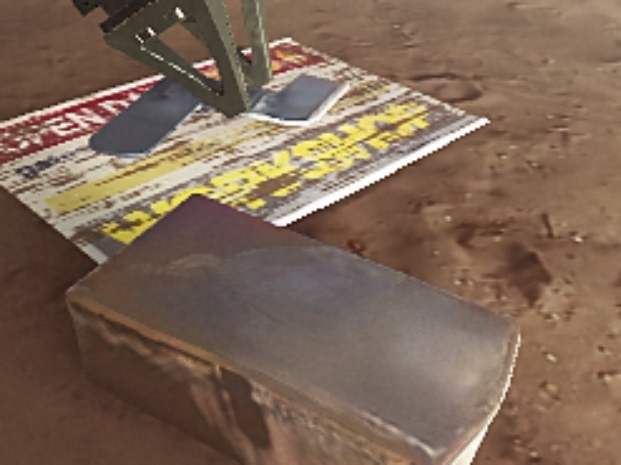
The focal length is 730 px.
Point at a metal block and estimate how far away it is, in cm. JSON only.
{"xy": [360, 378], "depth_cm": 37.4}
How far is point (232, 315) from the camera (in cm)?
40.5
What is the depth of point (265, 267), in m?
0.440
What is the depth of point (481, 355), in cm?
39.2
